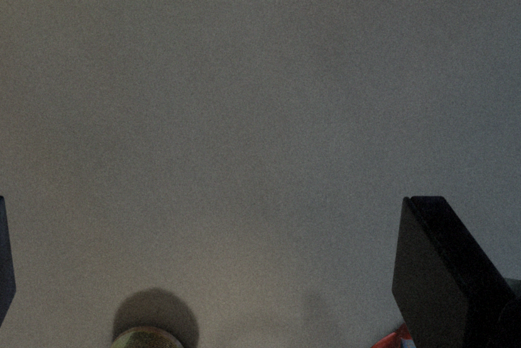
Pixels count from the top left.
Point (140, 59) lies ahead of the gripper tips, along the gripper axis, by 28.9 cm.
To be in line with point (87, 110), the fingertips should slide 7.3 cm to the left.
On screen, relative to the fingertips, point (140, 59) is higher.
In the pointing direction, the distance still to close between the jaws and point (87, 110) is 28.9 cm.
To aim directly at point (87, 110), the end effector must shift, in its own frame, down.
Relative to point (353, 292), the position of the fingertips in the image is higher.
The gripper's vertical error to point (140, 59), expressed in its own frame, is 3.6 cm down.
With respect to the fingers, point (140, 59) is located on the left.
